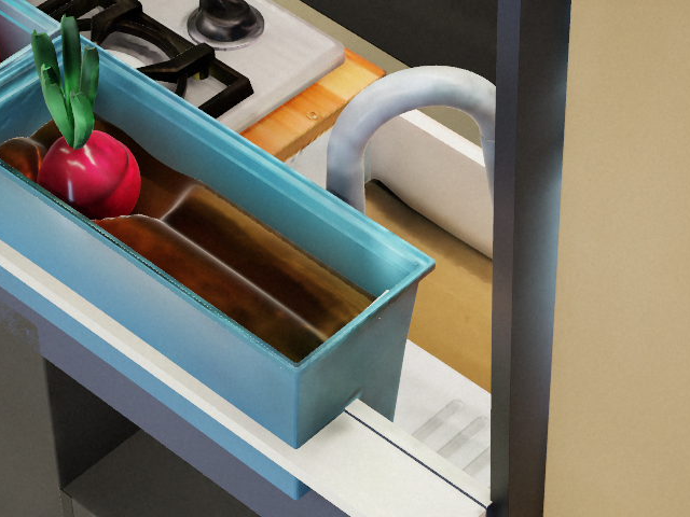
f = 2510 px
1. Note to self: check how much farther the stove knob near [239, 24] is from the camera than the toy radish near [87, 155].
0.29 m.
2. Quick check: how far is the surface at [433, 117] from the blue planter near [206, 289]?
1.17 m.
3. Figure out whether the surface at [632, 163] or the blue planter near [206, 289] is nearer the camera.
The surface at [632, 163].
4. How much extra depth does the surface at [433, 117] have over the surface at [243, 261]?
1.12 m.
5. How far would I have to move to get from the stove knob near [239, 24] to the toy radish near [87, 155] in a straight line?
0.31 m.
